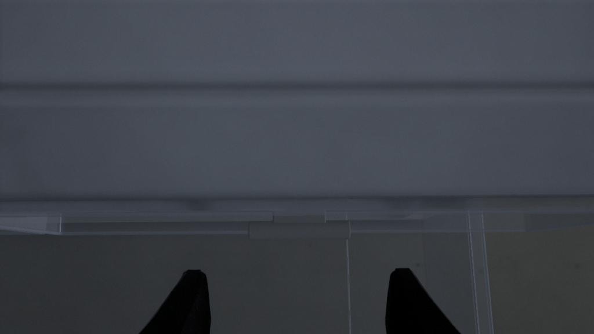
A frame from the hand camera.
Input: How do I reposition the tool tip sideways and up or down so it's aimed at point 503,322, in inches? Leave out the unit. Use signs: + is right and down.
Output: (+5.2, +5.4)
Input: How far are the gripper fingertips from point 578,279, in inches? Leave out the unit.
Output: 10.1
Input: How far left or right should I steer the arm to line up with point 499,275, in inches? Leave out the unit. Count right as positive.
Output: +5.2
Input: if the hand moves 10 in straight ahead, does it still fall short of point 499,275
Output: no
Input: tcp to point 503,322 along the approach axis, how far
Give it in inches. Leave out the unit.
Output: 4.6
